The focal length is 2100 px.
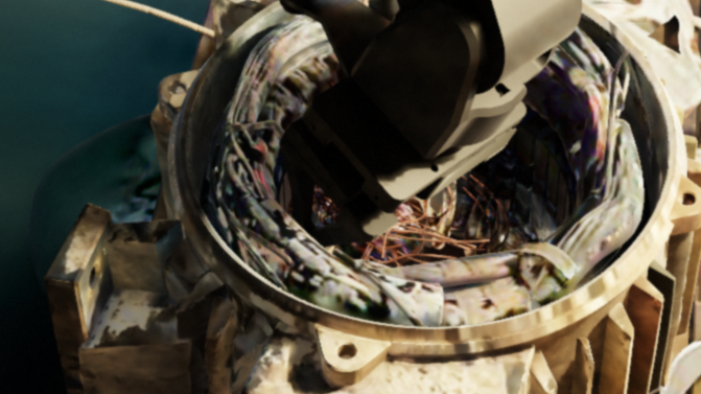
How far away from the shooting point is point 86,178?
87.76 inches

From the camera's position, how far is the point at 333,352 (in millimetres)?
947

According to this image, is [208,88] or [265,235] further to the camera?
[208,88]

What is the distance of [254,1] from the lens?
1122 mm

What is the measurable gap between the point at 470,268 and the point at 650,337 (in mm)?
98

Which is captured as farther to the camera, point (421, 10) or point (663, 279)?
point (663, 279)

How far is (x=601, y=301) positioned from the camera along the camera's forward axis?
3.173 ft

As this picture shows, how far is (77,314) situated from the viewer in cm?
99.6

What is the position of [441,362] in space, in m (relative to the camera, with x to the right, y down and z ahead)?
(0.041, 0.075, 0.954)

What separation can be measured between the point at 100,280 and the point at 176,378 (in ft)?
0.209

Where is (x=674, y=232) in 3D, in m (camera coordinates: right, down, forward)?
(0.155, 0.017, 1.004)

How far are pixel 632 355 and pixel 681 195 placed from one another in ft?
0.268

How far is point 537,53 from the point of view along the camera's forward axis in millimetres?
943

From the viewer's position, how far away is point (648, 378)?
1.027 m

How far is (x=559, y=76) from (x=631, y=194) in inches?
3.41

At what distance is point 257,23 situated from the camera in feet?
3.551
